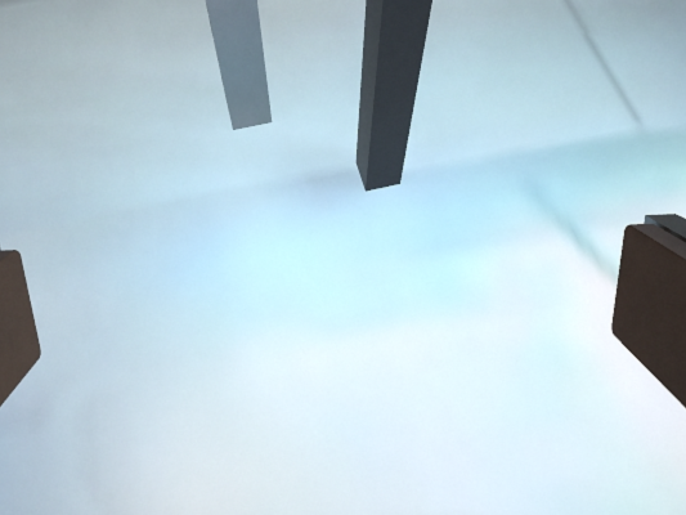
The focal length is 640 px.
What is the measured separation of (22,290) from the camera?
7.7 cm

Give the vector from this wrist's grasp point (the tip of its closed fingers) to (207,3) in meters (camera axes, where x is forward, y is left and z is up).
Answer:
(0.352, 0.090, 0.179)

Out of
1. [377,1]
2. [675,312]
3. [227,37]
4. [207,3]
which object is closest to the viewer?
[675,312]

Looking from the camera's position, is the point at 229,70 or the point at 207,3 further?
the point at 229,70

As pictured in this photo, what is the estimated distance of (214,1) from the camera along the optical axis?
17.08 inches

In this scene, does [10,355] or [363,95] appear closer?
[10,355]

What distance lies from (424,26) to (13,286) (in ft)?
1.147

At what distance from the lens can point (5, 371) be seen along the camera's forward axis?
0.072 metres

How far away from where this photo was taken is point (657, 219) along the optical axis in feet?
0.259

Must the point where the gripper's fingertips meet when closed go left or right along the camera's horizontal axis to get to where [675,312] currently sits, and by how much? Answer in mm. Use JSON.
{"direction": "right", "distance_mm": 38}

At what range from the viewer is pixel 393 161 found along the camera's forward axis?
0.499 meters

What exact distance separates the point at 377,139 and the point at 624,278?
399mm

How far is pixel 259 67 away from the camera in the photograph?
0.498 metres

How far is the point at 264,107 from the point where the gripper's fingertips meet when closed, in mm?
481

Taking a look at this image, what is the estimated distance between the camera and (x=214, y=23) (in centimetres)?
45.0

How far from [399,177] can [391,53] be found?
0.464 ft

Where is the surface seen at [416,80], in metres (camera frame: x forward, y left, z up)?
(0.423, -0.048, 0.117)

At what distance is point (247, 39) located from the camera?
0.470 meters

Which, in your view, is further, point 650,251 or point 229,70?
point 229,70

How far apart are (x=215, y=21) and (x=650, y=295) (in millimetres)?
430

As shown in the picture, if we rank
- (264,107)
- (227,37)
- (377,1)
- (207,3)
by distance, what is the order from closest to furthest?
(377,1) < (207,3) < (227,37) < (264,107)

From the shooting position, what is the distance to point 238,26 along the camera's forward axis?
0.458 meters

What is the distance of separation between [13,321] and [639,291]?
74 mm

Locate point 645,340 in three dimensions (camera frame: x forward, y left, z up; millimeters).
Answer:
(76, -35, -10)

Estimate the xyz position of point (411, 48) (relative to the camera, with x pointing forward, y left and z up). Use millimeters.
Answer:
(395, -42, 129)
